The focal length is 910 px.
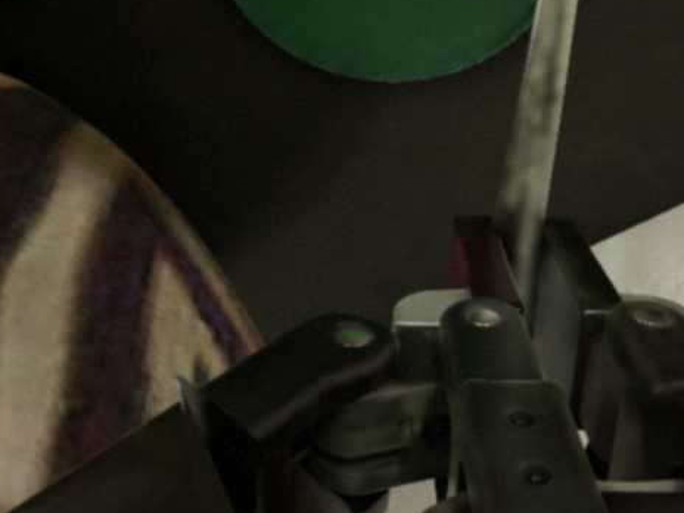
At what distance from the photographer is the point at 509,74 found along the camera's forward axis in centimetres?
25.7

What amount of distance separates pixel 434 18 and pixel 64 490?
0.176m

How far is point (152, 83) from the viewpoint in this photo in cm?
26.8

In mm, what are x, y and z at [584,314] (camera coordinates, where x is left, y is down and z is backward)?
(-36, 8, -134)

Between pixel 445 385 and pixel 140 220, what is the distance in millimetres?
113

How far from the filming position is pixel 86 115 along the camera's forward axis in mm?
280

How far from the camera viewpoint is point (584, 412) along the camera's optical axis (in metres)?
0.137

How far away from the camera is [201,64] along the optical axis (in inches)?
10.29

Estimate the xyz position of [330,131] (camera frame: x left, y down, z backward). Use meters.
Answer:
(0.003, -0.039, -0.279)

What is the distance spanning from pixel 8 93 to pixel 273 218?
111mm

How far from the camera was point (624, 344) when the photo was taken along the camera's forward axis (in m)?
0.120

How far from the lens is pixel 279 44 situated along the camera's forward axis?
24.5 centimetres

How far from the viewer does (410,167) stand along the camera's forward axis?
0.949ft

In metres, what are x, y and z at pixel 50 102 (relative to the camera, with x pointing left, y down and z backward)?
(0.078, -0.041, -0.243)

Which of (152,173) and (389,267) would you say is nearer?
(152,173)

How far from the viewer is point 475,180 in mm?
292

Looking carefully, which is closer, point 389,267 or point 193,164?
point 193,164

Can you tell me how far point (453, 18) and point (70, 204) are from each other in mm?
111

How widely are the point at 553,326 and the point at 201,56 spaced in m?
0.149

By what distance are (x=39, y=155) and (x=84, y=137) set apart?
0.034 meters
